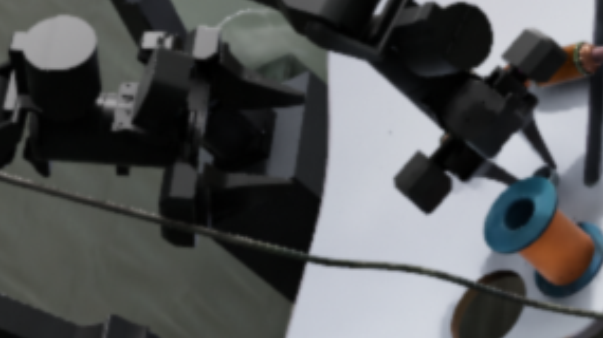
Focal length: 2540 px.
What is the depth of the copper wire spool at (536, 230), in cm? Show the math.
True span ≈ 10.5 cm
Edge pixels: (499, 196), (591, 280)
Span in the image = √((591 - 499)² + (280 - 196)²) = 125 px
Distance from the camera = focal length × true span / span in the image = 2540 × 10.5 / 125 = 213.4 cm
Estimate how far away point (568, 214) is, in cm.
220.7
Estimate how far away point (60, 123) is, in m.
2.004
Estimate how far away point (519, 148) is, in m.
2.304
